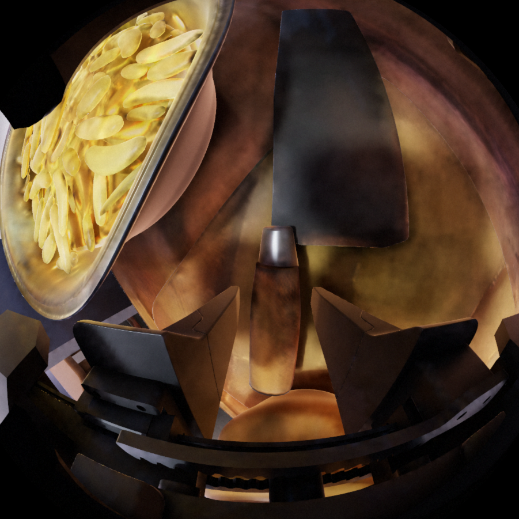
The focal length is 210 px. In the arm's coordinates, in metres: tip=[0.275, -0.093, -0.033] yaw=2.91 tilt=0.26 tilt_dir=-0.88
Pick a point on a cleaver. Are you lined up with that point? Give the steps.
Cleaver: pixel (328, 63)
Where the gripper would land: (276, 293)
Offset right in the picture ≈ 0.029 m
Offset up in the picture ≈ 0.136 m
Picture right, in the arm's axes = (cos(yaw), sin(yaw)) = (cos(2.91), sin(2.91)) = (-0.973, 0.230)
Picture up, in the arm's axes = (-sin(yaw), cos(yaw)) = (-0.230, -0.973)
Move = offset right * picture right + offset up * picture up = 0.029 * (-0.973, 0.230) + 0.136 * (-0.230, -0.973) = (-0.059, -0.126) m
Goal = tip + move = (0.275, -0.093) + (-0.059, -0.126) = (0.216, -0.219) m
Length of the move = sqrt((-0.059)^2 + (-0.126)^2) = 0.139 m
Lined up (within 0.02 m)? 0.139 >= 0.02, so no
